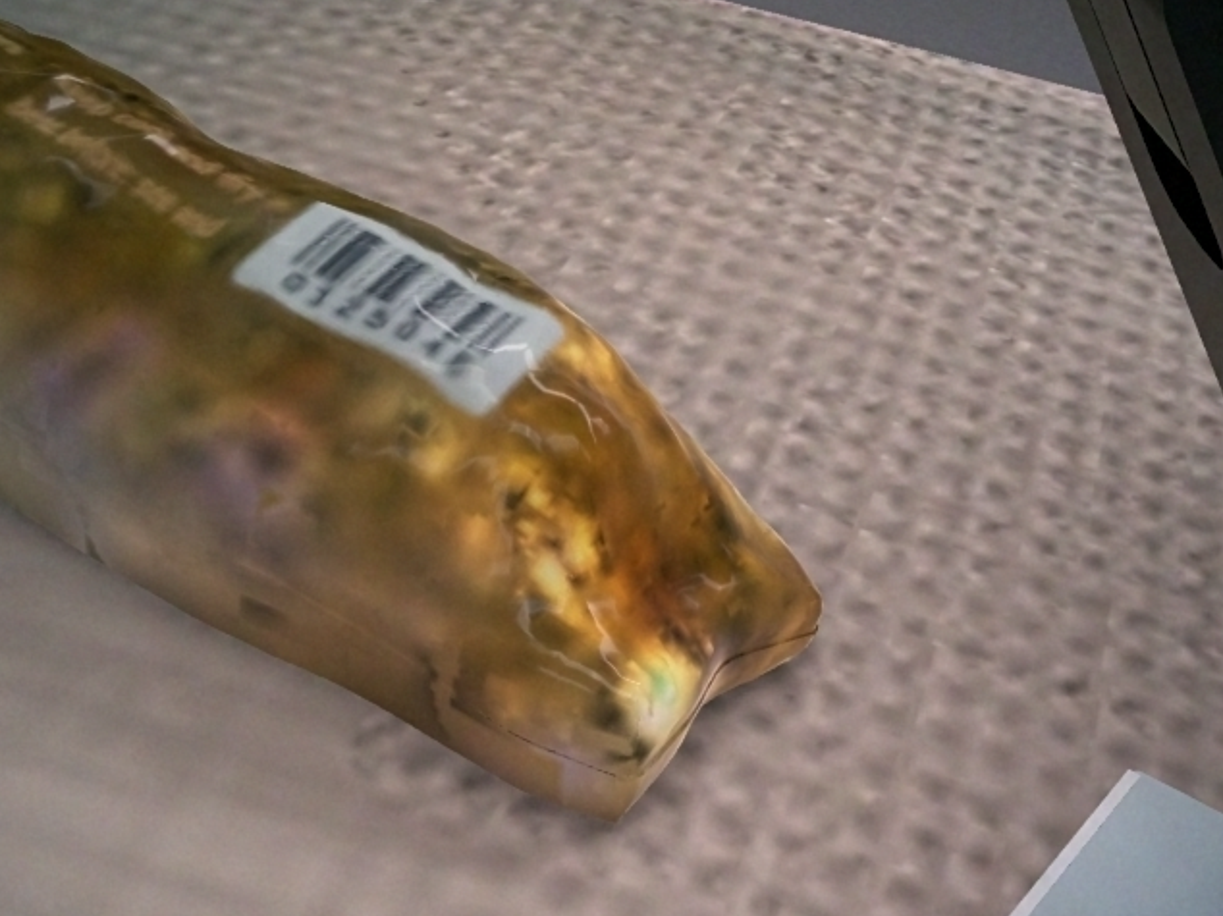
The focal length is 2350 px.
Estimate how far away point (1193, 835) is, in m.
0.24
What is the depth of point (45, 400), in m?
0.31
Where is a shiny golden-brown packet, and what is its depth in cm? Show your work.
Pixel: (168, 365)
Edge pixels: (156, 595), (366, 199)
Size in the image = √((366 − 156)² + (595 − 199)²) = 448 px
Physical size ≈ 5.9 cm
Distance = focal length × physical size ÷ size in the image = 2350 × 5.9 ÷ 448 = 30.9 cm
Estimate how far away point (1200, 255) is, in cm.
12.1
